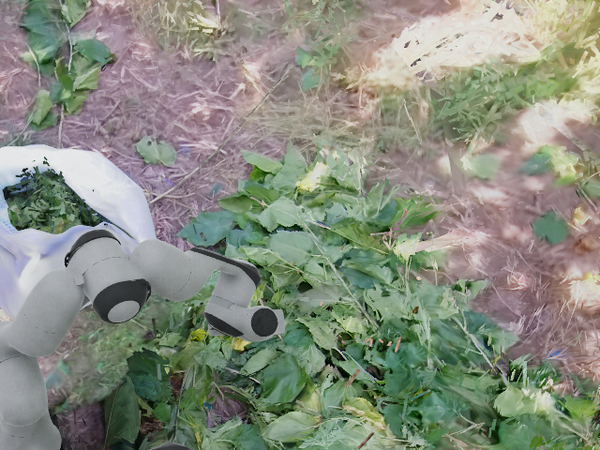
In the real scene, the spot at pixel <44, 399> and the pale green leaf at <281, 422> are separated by sixty-one centimetres, point to point.
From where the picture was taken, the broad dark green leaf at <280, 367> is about two hundred twenty-two centimetres away.
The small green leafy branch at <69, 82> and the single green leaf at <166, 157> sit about forty-six centimetres from each other.
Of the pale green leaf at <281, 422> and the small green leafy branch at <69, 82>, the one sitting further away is the small green leafy branch.
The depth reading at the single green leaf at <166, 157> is two hundred eighty-three centimetres.
